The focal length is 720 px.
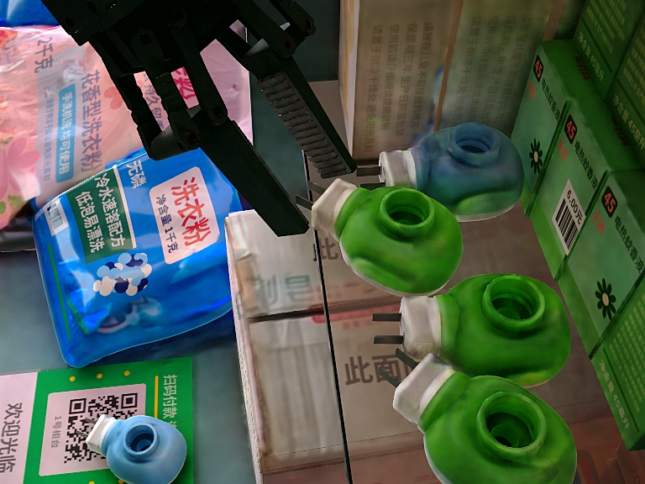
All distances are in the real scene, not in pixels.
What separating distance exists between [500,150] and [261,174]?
0.433 ft

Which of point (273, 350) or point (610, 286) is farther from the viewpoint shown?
point (273, 350)

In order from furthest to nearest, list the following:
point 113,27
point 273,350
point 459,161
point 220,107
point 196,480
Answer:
1. point 196,480
2. point 273,350
3. point 459,161
4. point 220,107
5. point 113,27

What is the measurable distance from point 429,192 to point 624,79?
11.2cm

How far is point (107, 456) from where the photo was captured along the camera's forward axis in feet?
1.888

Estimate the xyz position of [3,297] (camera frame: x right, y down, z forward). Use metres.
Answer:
(-0.309, 0.053, 0.696)

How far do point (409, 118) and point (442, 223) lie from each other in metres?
0.075

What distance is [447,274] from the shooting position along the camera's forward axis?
0.358 m

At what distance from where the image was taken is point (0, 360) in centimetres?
65.4

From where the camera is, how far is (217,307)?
2.138ft

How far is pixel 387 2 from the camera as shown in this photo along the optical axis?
342 mm

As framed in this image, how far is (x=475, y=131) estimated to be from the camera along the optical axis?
39.4cm

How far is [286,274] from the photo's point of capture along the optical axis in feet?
1.644

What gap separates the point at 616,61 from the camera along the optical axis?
32.3 cm

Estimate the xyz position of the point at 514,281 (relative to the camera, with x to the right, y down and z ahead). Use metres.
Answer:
(0.088, 0.018, 0.330)

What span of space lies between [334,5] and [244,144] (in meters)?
0.134

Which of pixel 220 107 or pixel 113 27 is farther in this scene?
pixel 220 107
